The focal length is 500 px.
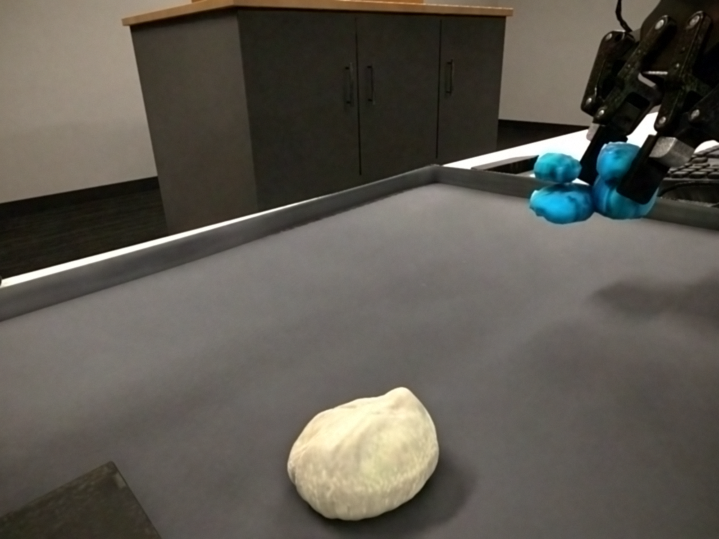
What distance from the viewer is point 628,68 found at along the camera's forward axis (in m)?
0.32

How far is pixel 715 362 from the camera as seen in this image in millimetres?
282

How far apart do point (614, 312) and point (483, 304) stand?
8.5cm

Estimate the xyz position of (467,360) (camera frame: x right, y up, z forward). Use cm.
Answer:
(6.2, -5.3, 29.1)

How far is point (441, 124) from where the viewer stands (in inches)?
82.76

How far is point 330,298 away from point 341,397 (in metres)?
0.12

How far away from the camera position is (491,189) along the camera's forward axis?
0.63 m

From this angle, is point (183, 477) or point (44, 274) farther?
point (44, 274)

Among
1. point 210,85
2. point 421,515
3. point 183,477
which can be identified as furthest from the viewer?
point 210,85

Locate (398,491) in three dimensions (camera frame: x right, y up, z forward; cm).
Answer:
(1.5, -8.3, 18.9)

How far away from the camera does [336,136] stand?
1763 mm

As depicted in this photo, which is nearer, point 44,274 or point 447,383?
point 447,383

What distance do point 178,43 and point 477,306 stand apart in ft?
5.77

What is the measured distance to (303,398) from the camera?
26.3 cm

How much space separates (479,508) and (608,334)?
0.17 m

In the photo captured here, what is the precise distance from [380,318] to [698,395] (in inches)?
7.17

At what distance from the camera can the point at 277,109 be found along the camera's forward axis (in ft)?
5.19

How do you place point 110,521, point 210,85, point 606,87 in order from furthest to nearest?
point 210,85 > point 606,87 > point 110,521

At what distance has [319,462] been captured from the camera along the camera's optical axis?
185 millimetres

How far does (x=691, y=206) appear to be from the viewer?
0.49m

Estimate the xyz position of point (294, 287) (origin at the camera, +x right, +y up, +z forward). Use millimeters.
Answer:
(-50, -14, 390)

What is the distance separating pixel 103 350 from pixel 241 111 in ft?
4.47
